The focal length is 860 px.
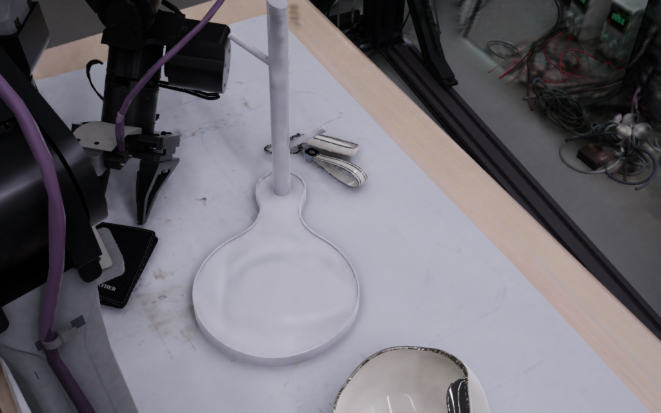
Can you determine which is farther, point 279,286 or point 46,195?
point 279,286

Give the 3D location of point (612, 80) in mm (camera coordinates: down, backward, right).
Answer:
(-317, -2178, 712)

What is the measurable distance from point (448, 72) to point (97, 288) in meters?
1.745

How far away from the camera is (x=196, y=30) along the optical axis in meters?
0.814

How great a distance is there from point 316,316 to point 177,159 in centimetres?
24.8

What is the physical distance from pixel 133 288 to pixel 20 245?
1.578ft

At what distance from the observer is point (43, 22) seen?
93.9 cm

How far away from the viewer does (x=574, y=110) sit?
209.3cm

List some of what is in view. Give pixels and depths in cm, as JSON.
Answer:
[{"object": "white peg stand", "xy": [277, 293], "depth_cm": 87.3}, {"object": "cream car key case", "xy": [332, 146], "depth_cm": 100.6}]

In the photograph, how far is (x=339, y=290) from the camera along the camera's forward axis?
87.7 cm

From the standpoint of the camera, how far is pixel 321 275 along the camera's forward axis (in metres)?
0.890

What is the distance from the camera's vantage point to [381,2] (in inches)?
85.42

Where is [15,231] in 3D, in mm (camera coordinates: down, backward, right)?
(12, -398, -145)

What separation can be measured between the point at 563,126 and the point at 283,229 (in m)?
1.266

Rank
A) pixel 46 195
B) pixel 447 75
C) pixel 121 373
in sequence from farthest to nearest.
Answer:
1. pixel 447 75
2. pixel 121 373
3. pixel 46 195

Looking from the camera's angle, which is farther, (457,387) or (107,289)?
(107,289)

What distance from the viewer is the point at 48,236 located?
0.413 m

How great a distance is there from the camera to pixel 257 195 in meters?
0.967
